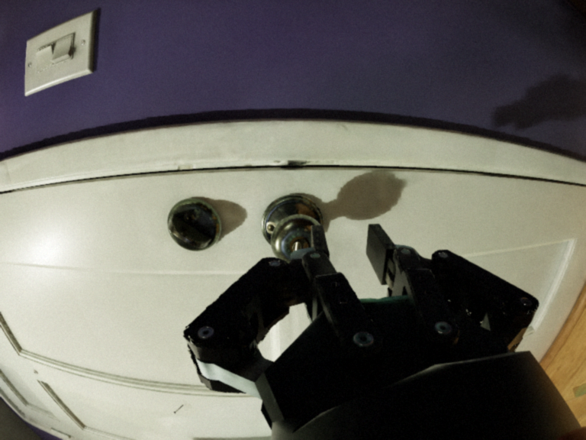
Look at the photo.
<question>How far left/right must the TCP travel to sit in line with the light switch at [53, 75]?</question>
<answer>left 0.317 meters</answer>
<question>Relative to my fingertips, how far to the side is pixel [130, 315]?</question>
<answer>left 0.286 meters</answer>
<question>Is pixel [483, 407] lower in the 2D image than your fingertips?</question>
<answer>yes</answer>
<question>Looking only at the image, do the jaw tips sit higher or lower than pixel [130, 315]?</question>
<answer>higher</answer>
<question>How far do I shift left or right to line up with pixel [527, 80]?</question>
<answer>right 0.309 meters</answer>
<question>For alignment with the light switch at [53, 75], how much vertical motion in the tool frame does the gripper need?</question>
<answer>up 0.161 meters</answer>
